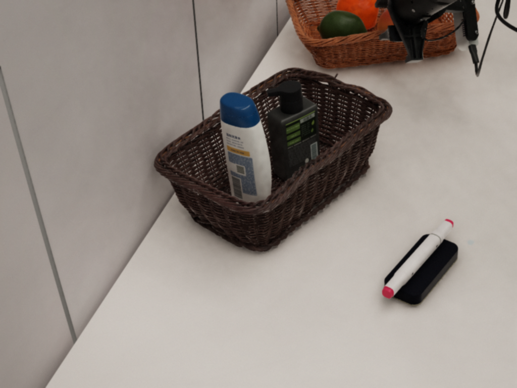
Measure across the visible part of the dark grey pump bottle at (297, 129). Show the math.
Actual size ≈ 6.8 cm
Opposite edges: (269, 132), (318, 128)
Apparent size = √((318 - 269)² + (132 - 128)²) = 49 px
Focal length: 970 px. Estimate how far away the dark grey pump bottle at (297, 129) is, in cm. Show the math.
Distance = focal length × actual size / apparent size = 970 × 6.8 / 49 = 134.6 cm
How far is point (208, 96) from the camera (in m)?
1.434
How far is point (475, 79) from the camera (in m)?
1.541
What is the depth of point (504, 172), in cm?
135.2
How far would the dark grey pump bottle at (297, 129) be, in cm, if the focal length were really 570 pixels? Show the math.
Distance = focal length × actual size / apparent size = 570 × 6.8 / 49 = 79.1 cm
